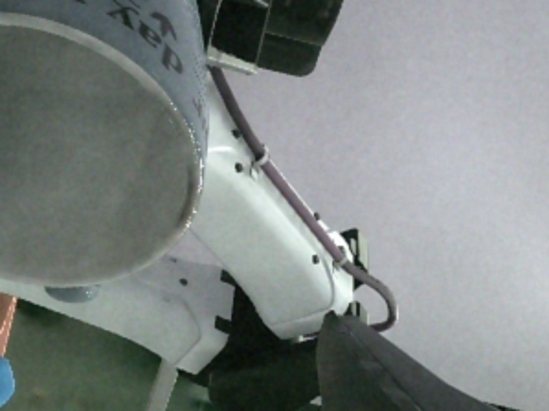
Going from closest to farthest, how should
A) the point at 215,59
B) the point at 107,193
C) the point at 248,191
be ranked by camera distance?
the point at 107,193, the point at 215,59, the point at 248,191

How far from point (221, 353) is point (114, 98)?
361 millimetres

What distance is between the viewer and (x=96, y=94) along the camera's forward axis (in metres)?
0.23

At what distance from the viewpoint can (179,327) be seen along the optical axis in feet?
1.83

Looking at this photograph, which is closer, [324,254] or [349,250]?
[324,254]

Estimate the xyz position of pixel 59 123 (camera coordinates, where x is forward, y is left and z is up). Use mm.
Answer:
(222, 56, 21)

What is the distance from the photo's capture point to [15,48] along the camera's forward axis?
0.23 m

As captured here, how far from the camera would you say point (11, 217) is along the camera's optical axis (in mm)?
199

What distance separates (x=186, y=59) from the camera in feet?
0.55

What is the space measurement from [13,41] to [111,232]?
0.214 feet

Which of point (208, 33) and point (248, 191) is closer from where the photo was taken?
point (208, 33)

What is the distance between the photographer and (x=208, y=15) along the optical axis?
0.21 metres

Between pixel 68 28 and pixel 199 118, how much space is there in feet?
0.10

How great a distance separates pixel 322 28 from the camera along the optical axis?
15.02 inches

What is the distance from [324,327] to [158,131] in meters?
0.08

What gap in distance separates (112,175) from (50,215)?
1.9 centimetres

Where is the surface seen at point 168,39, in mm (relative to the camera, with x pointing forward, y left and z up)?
(164, 20, 31)

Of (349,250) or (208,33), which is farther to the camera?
(349,250)

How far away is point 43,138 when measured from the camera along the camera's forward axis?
0.22 m

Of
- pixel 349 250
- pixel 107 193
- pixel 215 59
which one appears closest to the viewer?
pixel 107 193

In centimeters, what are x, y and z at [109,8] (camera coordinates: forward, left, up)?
(15.5, 3.0, 3.6)

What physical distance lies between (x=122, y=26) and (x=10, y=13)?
20mm

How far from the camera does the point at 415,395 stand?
4.25 inches
